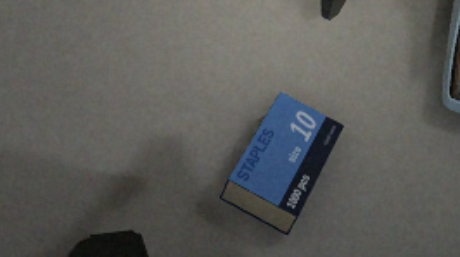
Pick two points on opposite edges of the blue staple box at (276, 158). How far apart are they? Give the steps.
Real span ≈ 2.8 cm
Endpoints: (249, 144), (316, 180)
Span in the image = √((316 − 249)² + (180 − 144)²) = 76 px
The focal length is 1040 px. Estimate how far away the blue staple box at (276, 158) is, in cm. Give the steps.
Depth = focal length × real span / span in the image = 1040 × 2.8 / 76 = 38.3 cm
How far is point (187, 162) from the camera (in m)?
0.389
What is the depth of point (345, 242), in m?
0.384
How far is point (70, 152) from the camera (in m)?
0.377
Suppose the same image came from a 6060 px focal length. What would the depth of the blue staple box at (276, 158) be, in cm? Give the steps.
Depth = focal length × real span / span in the image = 6060 × 2.8 / 76 = 223.3 cm
